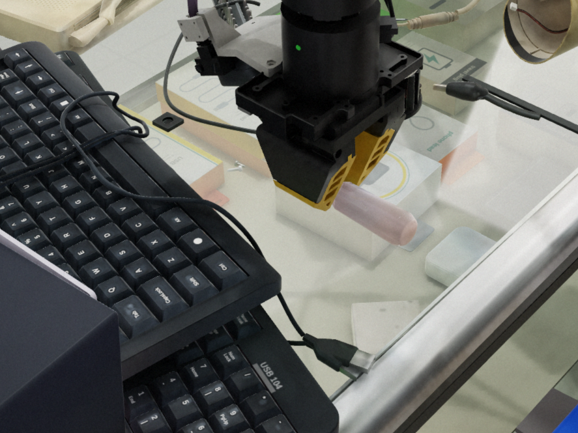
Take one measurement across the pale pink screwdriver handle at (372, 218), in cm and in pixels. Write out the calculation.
Physical size ≈ 2.2 cm
Edges: (367, 229), (383, 199)
Size in the image = √((383 − 367)² + (229 − 199)²) = 34 px
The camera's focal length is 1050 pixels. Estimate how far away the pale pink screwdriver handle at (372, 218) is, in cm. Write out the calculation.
Distance from the camera = focal length × physical size / size in the image = 1050 × 2.2 / 34 = 67.9 cm
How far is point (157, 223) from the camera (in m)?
0.64
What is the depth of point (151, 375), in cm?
59.8
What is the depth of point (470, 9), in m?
0.91
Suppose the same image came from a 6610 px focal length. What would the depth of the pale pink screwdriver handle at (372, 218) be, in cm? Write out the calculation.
Distance from the camera = focal length × physical size / size in the image = 6610 × 2.2 / 34 = 427.7 cm
